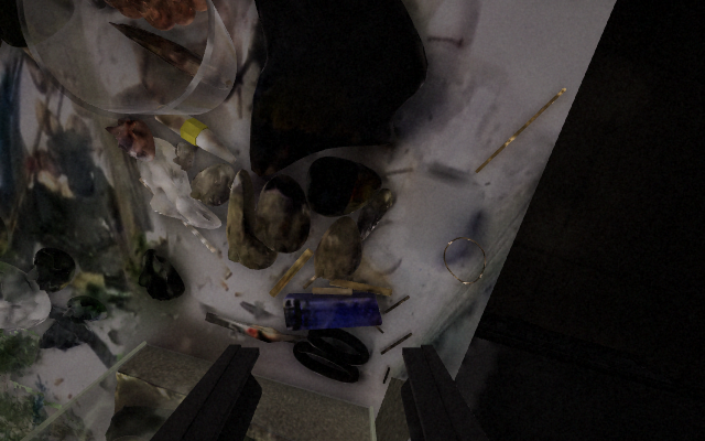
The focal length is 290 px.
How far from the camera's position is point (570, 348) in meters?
0.619

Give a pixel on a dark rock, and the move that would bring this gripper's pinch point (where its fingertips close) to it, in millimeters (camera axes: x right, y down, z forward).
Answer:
[328,189], offset (-10, -85, 103)

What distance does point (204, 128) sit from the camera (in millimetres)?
237

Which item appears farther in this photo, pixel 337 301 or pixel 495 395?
pixel 495 395

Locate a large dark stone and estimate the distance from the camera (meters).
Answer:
(307, 104), 0.227 meters

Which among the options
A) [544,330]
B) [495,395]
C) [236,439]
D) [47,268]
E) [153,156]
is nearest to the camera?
[236,439]

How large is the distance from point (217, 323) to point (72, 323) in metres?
0.144

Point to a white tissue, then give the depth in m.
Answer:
[163,201], 0.246 m

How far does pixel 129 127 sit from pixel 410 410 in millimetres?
284

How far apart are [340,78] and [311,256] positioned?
0.497ft

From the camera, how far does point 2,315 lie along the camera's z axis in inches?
10.38

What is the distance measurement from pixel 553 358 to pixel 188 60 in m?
0.669

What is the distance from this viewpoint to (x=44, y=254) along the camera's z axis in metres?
0.261

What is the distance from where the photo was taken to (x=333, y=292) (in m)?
0.266

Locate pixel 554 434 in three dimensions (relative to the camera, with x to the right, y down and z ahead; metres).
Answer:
(0.375, 0.397, 0.530)

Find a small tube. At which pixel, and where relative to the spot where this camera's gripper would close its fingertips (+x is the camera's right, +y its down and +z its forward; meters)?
(185, 124), offset (-0.127, -0.138, 0.112)

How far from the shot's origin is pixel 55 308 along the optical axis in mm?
274

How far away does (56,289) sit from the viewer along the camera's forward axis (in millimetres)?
265

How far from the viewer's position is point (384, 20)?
0.212 metres

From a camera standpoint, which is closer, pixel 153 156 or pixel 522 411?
pixel 153 156

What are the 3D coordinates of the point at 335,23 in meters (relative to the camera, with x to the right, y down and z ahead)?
(-0.013, -0.149, 0.217)

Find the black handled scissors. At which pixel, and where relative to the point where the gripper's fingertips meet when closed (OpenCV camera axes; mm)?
(239,326), offset (-100, 42, 155)
